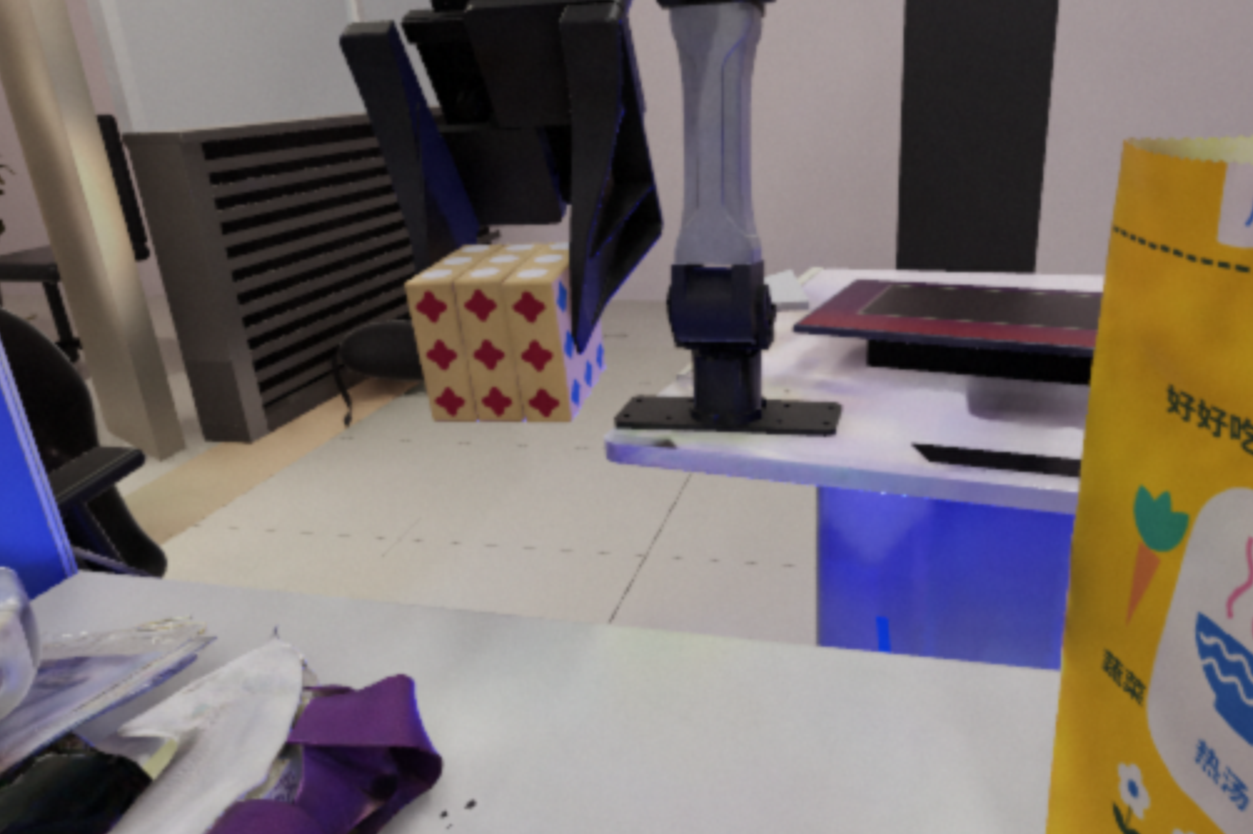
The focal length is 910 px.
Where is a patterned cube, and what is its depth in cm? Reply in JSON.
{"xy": [482, 308], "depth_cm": 33.5}
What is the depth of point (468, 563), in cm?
209.7
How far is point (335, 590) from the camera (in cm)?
200.9
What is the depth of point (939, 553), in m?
0.877
